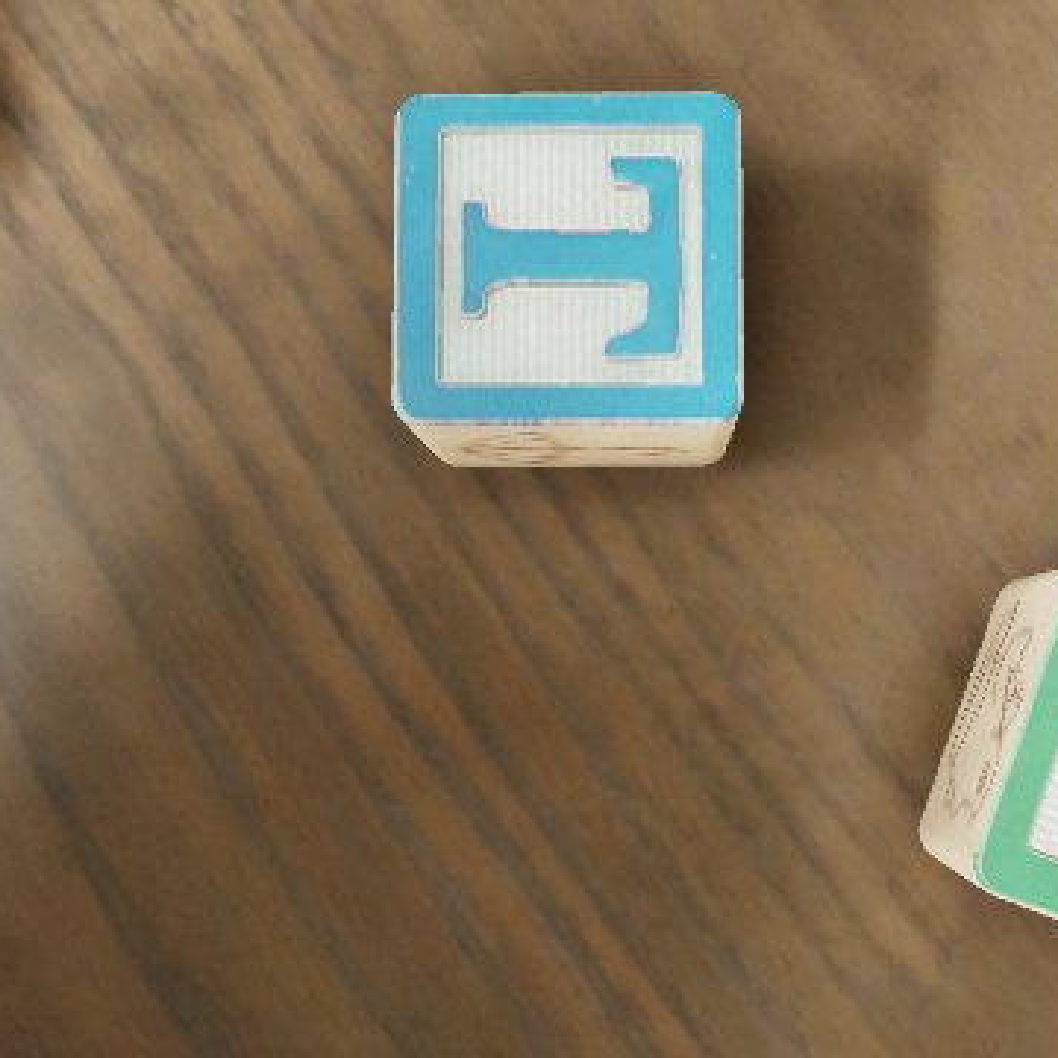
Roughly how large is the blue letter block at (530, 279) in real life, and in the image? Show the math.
True size ≈ 3.0 cm
Edge pixels: (394, 279), (740, 279)
Size in the image = 740 - 394 = 346 px
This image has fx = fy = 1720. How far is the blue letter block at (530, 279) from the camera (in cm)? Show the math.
Distance from the camera = focal length · true size / size in the image = 1720 · 3.0 / 346 = 14.9 cm
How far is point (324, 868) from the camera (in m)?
0.18
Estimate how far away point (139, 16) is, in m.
0.18
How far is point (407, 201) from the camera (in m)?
0.15
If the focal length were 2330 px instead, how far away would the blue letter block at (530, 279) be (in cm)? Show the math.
Distance from the camera = focal length · true size / size in the image = 2330 · 3.0 / 346 = 20.2 cm
